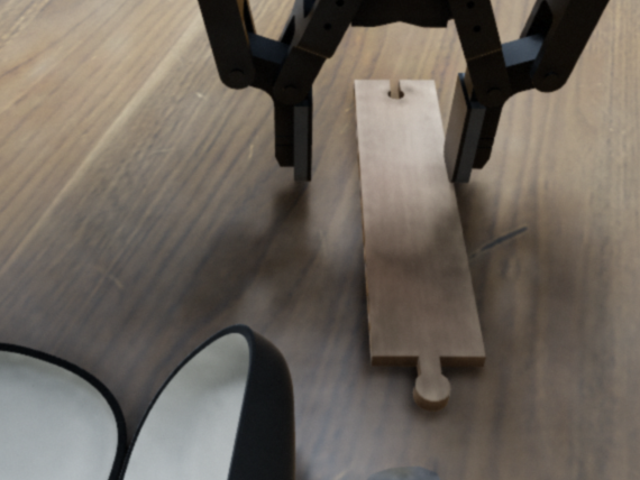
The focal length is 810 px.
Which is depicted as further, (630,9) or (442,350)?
(630,9)

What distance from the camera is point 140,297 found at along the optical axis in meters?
0.28

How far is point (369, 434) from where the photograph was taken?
0.807ft

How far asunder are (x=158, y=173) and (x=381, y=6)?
119 millimetres

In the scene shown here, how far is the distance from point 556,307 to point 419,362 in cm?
5.8

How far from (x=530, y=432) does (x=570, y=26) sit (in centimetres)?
12.9

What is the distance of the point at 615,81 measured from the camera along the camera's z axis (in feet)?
1.23

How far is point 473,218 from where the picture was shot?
0.31 meters

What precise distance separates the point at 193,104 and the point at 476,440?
0.637 feet

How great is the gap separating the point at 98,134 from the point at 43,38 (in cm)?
8.5

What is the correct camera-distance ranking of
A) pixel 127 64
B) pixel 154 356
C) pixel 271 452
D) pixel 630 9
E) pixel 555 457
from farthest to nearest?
1. pixel 630 9
2. pixel 127 64
3. pixel 154 356
4. pixel 555 457
5. pixel 271 452

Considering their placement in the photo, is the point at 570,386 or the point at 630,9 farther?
the point at 630,9

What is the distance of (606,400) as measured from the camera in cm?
25.6

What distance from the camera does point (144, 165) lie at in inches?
12.98

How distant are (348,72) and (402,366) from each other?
166 mm

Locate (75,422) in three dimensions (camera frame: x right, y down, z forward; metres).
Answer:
(-0.072, 0.054, 0.238)

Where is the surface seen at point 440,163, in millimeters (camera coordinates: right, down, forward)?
(48, -31, 324)

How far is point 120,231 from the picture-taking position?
303 millimetres

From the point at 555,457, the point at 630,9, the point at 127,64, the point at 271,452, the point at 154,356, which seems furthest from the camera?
the point at 630,9

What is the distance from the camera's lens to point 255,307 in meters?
0.28

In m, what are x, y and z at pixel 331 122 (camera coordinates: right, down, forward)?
(0.005, -0.051, 0.351)

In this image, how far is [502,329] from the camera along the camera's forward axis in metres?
0.28

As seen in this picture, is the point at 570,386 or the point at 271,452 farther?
the point at 570,386
